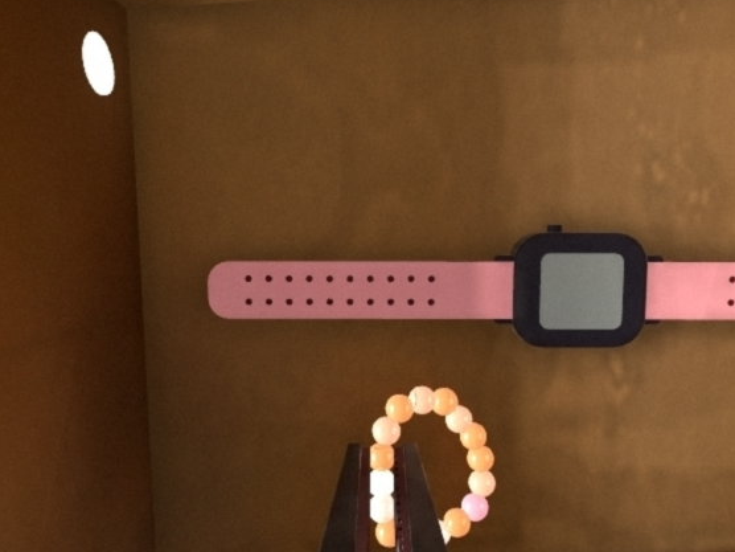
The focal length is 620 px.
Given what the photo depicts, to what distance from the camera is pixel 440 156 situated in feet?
0.717

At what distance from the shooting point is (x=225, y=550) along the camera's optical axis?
23.6 cm

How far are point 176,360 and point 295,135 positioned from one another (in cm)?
9.3

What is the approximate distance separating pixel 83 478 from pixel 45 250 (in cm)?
6.7

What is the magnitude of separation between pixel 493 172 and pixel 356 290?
0.064m

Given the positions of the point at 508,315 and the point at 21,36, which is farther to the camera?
the point at 508,315

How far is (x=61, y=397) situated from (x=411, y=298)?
110 mm

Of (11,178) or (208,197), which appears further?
(208,197)

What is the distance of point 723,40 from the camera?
0.212 metres

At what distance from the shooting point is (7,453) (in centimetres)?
14.4

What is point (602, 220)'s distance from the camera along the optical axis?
8.64 inches

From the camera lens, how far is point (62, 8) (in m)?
0.177

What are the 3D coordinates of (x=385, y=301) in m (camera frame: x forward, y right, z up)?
(0.213, 0.006, -0.009)

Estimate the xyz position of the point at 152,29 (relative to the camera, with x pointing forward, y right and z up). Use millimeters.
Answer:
(217, -75, 86)

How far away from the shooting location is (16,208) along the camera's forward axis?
15.2 cm

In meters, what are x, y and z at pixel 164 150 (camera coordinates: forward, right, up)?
(0.221, -0.072, 0.045)

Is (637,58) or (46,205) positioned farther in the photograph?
(637,58)

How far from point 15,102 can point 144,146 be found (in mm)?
68

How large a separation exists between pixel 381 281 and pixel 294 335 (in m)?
0.040

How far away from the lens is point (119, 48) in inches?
8.30

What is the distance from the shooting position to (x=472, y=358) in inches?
8.89
